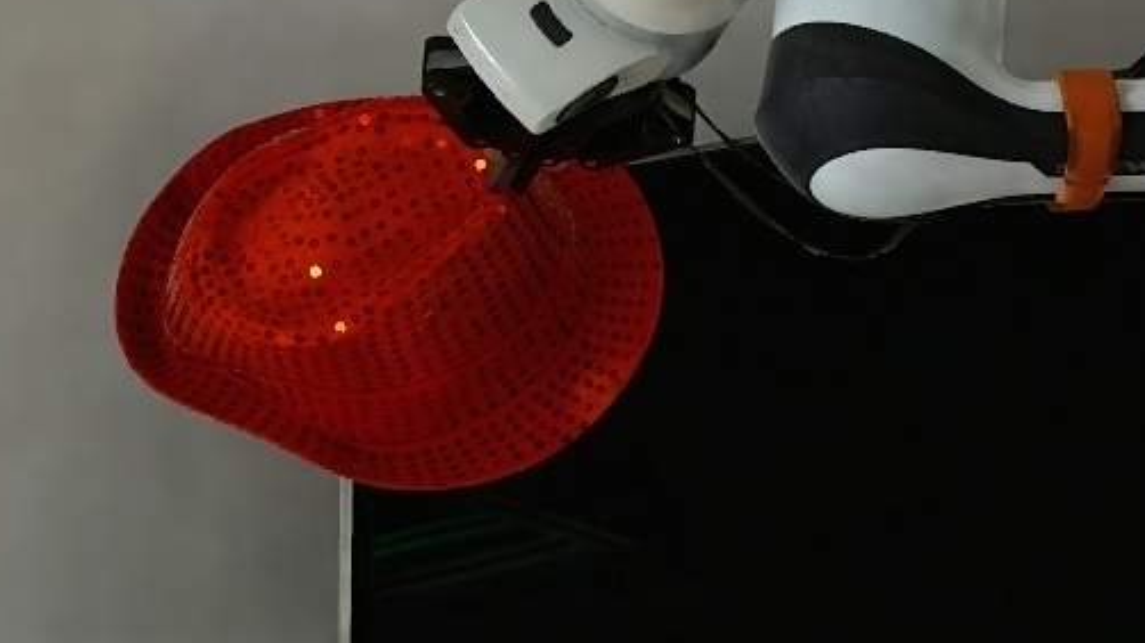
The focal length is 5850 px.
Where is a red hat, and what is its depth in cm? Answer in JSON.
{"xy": [286, 322], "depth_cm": 266.5}
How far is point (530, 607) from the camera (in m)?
2.860
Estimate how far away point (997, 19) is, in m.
2.428
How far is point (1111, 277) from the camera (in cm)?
306.5
